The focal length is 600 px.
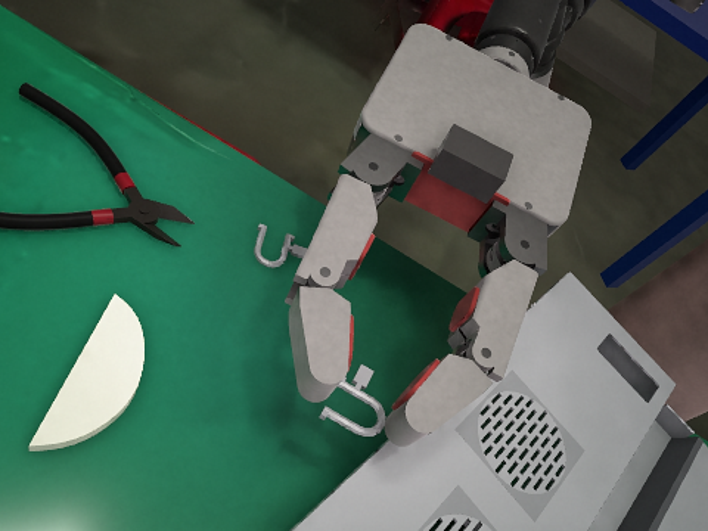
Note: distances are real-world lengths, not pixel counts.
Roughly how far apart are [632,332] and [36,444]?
588mm

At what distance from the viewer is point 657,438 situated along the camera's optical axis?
1.538 ft

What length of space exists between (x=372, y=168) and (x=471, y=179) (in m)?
0.058

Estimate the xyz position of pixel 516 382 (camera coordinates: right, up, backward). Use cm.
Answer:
(11.1, -8.0, -40.3)

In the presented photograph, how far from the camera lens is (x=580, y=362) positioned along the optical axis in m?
0.436

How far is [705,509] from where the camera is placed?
421 mm

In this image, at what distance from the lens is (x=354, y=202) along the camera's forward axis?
33.3 centimetres

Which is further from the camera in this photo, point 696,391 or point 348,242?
point 696,391

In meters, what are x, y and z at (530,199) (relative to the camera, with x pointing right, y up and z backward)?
(0.109, 0.041, -0.366)

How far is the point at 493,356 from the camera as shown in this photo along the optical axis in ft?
1.023

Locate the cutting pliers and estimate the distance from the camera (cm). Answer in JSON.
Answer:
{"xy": [146, 208], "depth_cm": 40.0}

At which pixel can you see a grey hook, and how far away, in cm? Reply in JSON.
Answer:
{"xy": [301, 251], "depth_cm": 43.7}

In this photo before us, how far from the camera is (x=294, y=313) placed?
313mm

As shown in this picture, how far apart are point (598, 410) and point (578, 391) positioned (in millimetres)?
18

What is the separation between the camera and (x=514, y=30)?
1.422ft

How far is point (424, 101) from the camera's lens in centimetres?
38.0

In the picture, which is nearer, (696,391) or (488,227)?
(488,227)

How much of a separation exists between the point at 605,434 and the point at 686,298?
266 millimetres

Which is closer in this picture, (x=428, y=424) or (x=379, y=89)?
(x=428, y=424)
